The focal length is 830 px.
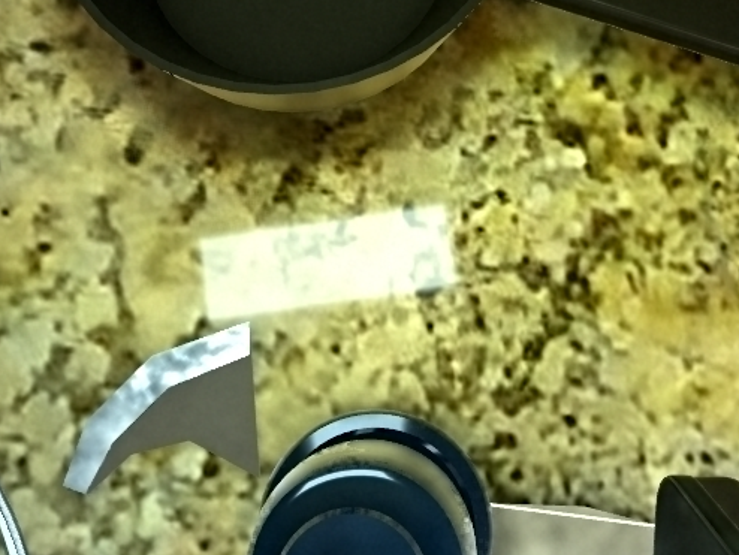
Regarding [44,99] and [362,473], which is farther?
[44,99]

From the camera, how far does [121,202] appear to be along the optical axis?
0.892ft

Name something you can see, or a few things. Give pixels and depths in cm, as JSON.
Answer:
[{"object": "blue food processor blade", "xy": [388, 479], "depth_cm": 12.7}]

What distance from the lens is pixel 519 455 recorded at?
24.9 centimetres

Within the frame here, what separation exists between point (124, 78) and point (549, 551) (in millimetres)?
202

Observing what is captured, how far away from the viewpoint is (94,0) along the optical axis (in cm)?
24.7

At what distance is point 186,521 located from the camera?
248 millimetres

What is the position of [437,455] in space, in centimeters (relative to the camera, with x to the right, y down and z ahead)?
(1.9, 5.0, 23.2)

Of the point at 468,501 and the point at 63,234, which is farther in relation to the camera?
the point at 63,234

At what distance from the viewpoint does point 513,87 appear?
0.277m

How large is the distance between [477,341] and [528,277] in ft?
0.087

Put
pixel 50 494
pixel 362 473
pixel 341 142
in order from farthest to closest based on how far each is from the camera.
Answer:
pixel 341 142 → pixel 50 494 → pixel 362 473

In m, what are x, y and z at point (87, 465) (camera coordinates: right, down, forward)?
(-0.084, 0.056, 0.249)

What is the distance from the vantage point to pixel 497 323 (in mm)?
259

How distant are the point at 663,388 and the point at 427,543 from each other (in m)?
0.152

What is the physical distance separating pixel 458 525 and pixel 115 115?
202 millimetres

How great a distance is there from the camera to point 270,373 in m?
0.257

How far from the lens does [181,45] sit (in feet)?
0.890
